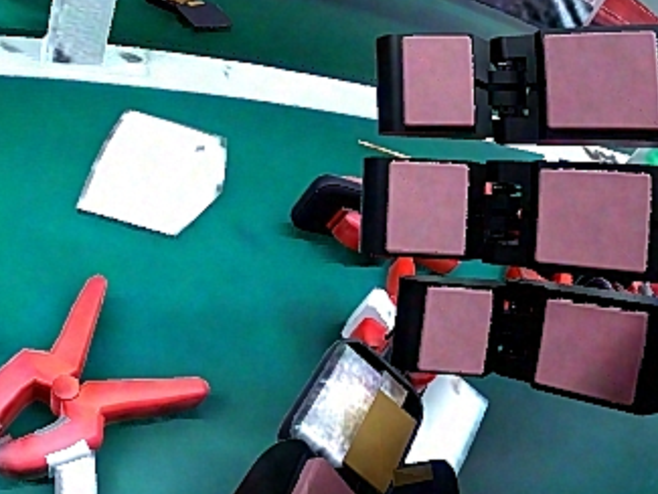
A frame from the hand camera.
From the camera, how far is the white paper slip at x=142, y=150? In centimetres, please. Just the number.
26.1
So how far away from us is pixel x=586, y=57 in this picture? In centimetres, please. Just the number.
11.7
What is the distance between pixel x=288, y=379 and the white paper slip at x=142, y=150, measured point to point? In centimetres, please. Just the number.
13.6
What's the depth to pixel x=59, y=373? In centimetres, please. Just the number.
15.9
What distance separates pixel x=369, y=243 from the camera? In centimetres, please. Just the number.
14.5
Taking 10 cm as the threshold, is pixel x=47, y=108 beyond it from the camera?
Yes.
